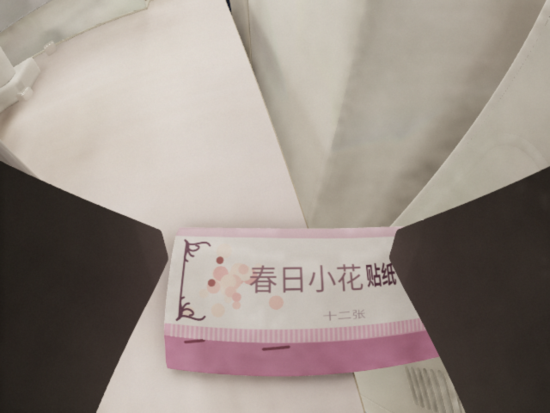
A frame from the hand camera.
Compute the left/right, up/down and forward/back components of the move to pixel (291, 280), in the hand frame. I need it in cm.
right by 0.5; down by 3.0; forward by 1.5
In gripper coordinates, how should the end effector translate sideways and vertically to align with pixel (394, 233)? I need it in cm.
right by 5.5; down by 1.9
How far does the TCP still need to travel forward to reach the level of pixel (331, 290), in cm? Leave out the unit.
1.1
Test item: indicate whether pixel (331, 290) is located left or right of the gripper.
right
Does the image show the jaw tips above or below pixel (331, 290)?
above
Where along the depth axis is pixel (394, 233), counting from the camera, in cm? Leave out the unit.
11.9
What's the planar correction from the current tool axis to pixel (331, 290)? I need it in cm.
right by 2.2; down by 3.2
